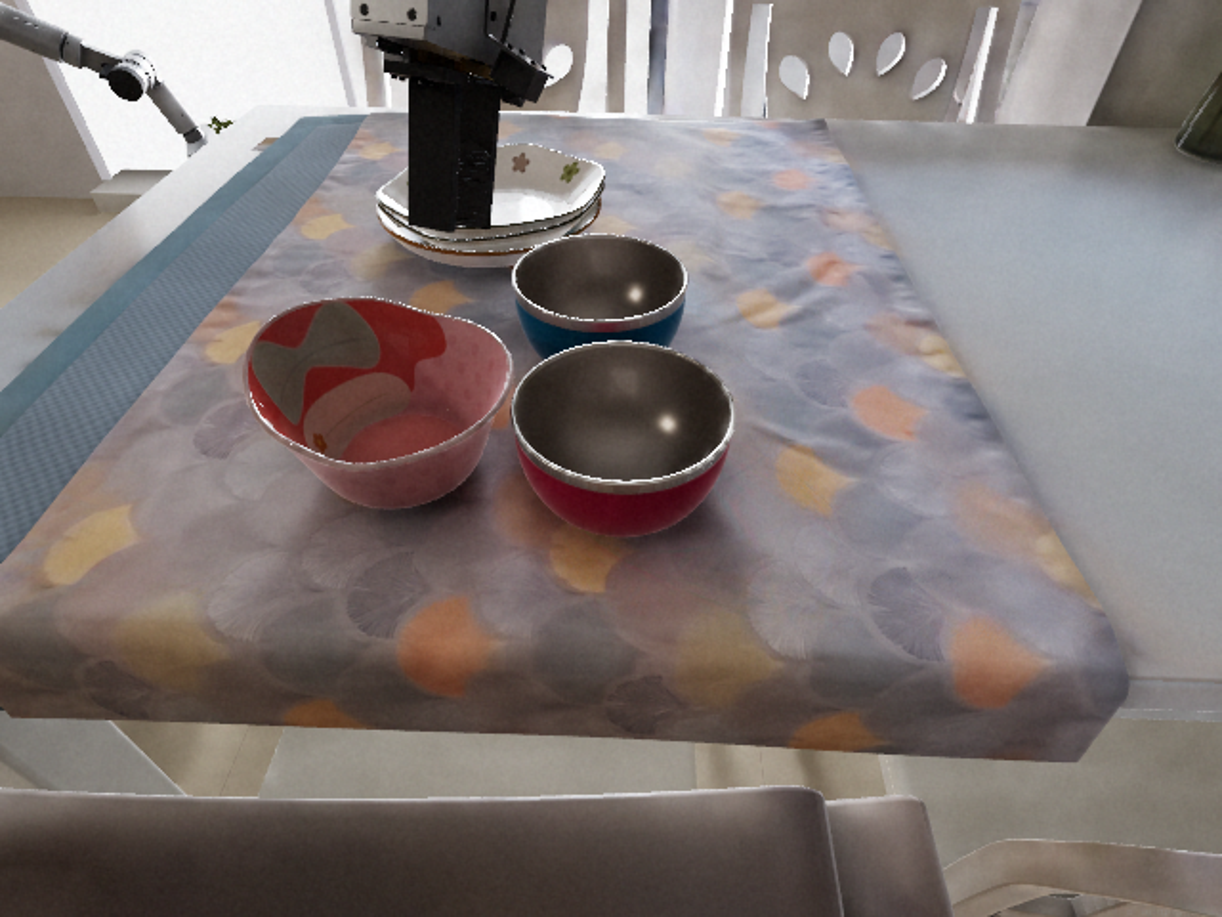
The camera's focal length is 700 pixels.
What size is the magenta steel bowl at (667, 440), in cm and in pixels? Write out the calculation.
Real size ≈ 11.9 cm
Edges: (515, 439), (728, 439)
Size in pixels = 728 − 515 = 213 px
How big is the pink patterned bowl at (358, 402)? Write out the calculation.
Real size ≈ 14.1 cm
Edges: (242, 369), (490, 431)
Size in pixels = √((490 − 242)² + (431 − 369)²) = 256 px
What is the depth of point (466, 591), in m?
0.36
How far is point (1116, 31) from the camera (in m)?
0.88
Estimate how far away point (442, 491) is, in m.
0.40
